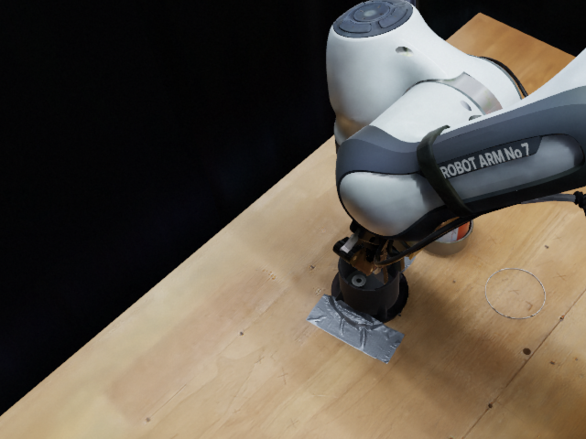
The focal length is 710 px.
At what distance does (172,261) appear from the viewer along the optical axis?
139.6 centimetres

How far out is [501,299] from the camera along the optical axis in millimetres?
949

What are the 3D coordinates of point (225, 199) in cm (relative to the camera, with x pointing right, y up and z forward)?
(-14.5, 4.2, 154.1)

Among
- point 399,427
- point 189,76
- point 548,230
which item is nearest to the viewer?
point 399,427

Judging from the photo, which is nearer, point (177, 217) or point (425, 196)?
point (425, 196)

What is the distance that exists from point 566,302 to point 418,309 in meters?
0.194

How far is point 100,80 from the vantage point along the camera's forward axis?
103.3 cm

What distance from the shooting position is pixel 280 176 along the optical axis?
5.271 ft

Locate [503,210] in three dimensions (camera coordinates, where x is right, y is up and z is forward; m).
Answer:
(0.307, 0.013, 1.035)

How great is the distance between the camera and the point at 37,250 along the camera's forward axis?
3.804 ft

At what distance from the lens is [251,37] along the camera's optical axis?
1293mm

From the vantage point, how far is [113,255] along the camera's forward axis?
4.230 feet

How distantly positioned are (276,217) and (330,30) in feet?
1.593

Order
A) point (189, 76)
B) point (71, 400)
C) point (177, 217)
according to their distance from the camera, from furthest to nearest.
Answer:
point (177, 217) > point (189, 76) > point (71, 400)

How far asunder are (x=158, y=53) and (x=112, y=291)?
0.497m

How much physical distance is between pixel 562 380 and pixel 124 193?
2.396 feet

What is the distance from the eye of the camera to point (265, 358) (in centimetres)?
93.2

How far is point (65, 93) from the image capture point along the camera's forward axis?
99.3 cm

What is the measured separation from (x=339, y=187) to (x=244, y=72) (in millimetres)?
820

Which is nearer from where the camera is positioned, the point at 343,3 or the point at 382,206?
the point at 382,206

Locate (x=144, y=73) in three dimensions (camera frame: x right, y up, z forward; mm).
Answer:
(-223, 219, 1076)

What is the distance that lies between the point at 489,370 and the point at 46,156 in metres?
0.693

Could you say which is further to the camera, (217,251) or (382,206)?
(217,251)
